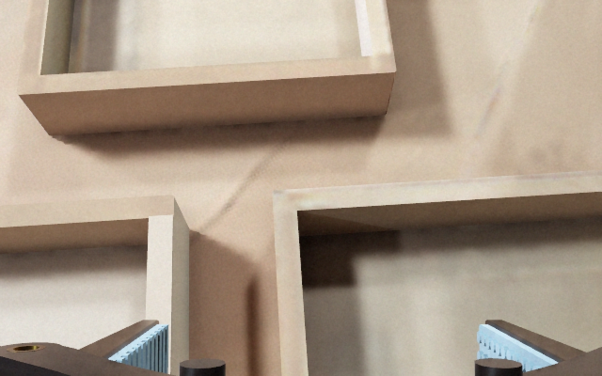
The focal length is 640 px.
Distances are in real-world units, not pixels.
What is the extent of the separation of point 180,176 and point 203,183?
0.51 inches

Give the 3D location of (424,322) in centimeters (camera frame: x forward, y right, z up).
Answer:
(28.5, 5.5, -6.0)

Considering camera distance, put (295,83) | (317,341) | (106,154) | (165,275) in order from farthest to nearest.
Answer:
(106,154)
(295,83)
(317,341)
(165,275)

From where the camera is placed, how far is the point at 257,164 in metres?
0.325

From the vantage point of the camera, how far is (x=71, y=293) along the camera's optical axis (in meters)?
0.291

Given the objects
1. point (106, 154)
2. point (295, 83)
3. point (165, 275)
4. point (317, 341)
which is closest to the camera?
point (165, 275)

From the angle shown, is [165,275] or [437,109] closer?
[165,275]

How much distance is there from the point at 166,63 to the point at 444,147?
0.153m

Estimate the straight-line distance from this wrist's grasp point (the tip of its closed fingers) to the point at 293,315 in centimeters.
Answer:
6.9

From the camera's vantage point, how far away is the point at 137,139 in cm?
33.1

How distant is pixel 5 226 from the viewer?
0.269 metres

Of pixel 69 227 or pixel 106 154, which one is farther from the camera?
pixel 106 154

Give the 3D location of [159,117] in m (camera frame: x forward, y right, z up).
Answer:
(0.322, -0.071, 0.036)

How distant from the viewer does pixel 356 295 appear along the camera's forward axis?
290mm

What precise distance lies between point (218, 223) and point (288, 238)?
0.058 m

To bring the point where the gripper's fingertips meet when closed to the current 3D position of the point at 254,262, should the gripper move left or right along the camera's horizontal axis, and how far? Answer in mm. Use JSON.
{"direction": "left", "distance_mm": 28}

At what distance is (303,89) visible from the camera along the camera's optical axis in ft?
1.010

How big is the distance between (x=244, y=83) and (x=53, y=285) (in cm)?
12.8

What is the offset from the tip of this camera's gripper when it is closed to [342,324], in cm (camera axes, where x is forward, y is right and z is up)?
(10.0, 1.3, -1.3)

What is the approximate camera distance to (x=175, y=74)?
0.982 ft

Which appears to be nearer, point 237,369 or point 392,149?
point 237,369

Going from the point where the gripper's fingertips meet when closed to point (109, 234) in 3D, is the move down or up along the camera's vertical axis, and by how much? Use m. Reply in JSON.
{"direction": "up", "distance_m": 0.028}

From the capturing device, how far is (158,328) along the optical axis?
16.5 cm

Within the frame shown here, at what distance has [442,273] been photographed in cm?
29.4

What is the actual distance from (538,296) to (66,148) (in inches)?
9.54

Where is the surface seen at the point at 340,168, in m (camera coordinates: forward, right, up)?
(0.324, 0.020, 0.010)

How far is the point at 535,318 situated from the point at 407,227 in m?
0.069
